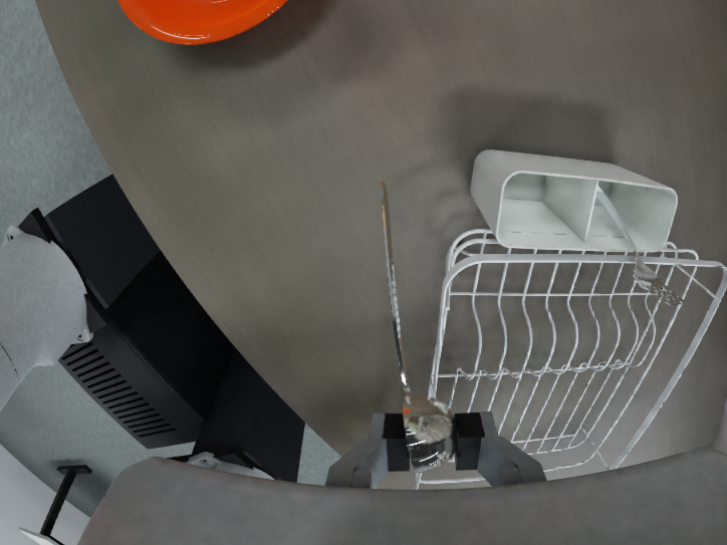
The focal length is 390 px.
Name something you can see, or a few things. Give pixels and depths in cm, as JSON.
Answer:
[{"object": "silver utensil", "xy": [650, 283], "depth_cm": 22.4}, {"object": "silver spoon", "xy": [431, 430], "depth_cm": 12.3}, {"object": "white wire dish rack", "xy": [483, 258], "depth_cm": 25.4}, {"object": "white cutlery holder", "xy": [564, 188], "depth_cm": 28.0}]

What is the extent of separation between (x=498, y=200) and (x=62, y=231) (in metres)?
0.483

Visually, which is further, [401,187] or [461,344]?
[461,344]

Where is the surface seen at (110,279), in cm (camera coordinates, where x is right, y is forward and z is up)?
(-33.5, 43.9, -1.4)

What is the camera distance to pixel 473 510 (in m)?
0.085

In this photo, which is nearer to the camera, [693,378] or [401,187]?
[401,187]

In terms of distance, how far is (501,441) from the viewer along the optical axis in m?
0.120

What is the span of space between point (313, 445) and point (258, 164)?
171.6 cm

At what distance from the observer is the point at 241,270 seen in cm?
38.2

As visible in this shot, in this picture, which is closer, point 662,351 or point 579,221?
point 579,221

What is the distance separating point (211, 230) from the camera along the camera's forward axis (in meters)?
0.360

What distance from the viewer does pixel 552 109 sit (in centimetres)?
28.5

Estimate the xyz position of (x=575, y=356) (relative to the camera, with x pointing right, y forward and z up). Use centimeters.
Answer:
(26.6, 43.3, -11.2)

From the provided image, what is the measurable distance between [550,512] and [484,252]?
0.302 metres

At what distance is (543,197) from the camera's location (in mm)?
321

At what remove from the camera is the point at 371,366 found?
443 mm

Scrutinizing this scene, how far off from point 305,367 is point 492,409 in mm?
253

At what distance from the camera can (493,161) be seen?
0.866 ft
